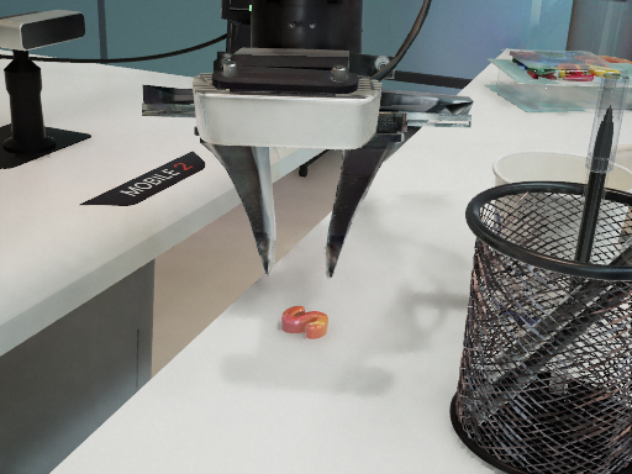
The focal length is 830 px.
Prompt: What's the camera's distance to the orange letter seen at (298, 315)?
Response: Roughly 17.1 inches.

Prompt: the depth at the surface at (353, 404)?
Response: Estimated at 14.5 inches.

Prompt: How far away from the viewer does the surface at (361, 447) sit?
Response: That's 13.4 inches.

Prompt: How far from the black mesh pen container seen at (528, 438) is the surface at (70, 352)?
Response: 22.7 inches or so.

Prompt: Give the depth of the black mesh pen container seen at (528, 438) relative to the camera.
Response: It's roughly 12.5 inches from the lens.

